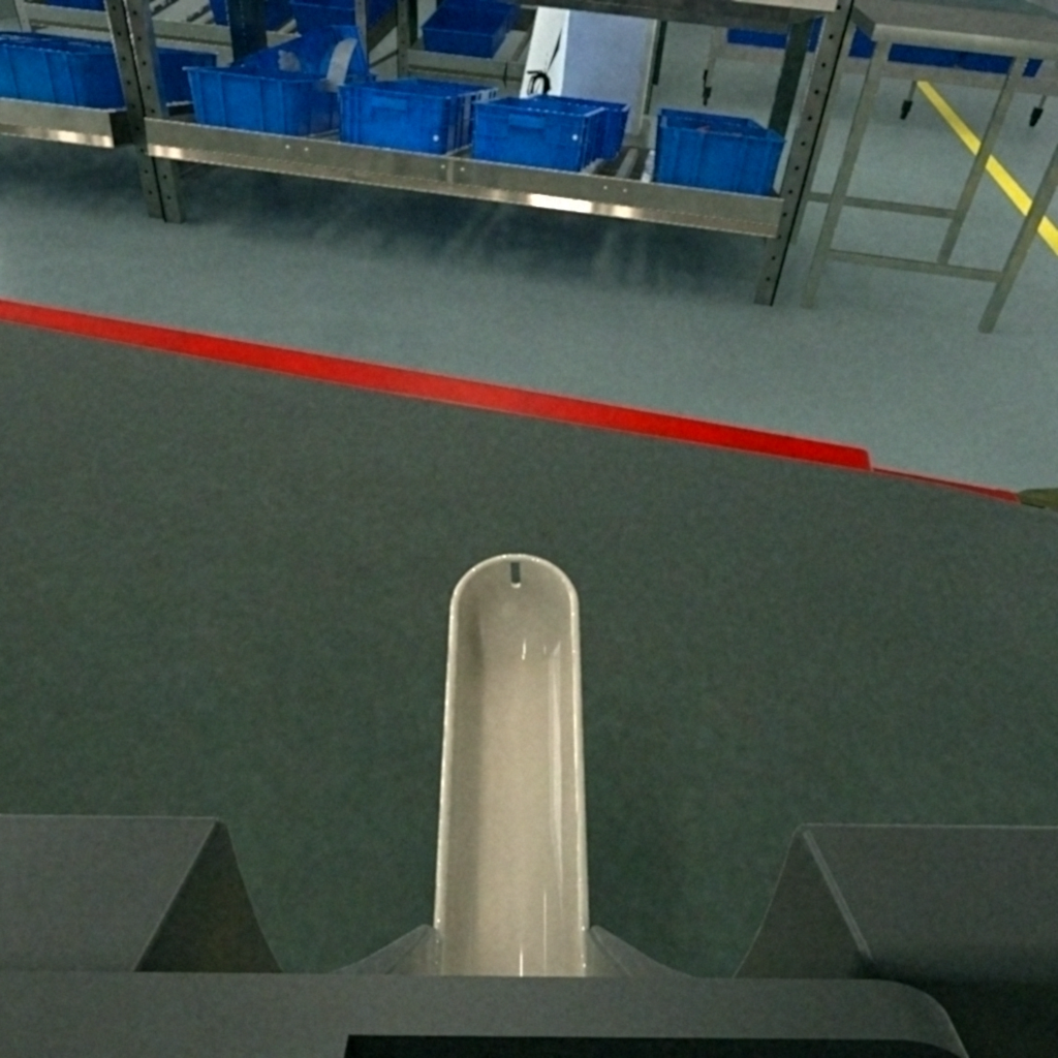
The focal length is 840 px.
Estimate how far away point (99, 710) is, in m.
0.306
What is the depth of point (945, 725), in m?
0.331
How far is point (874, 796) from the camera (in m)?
0.302
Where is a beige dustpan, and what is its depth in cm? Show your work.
Location: (485, 826)
Edges: (442, 764), (583, 767)
Span in pixels = sqrt((583 - 442)**2 + (767 - 764)**2) = 141 px
True span ~ 2.8 cm
Depth = focal length * true span / span in pixels = 840 * 2.8 / 141 = 16.7 cm
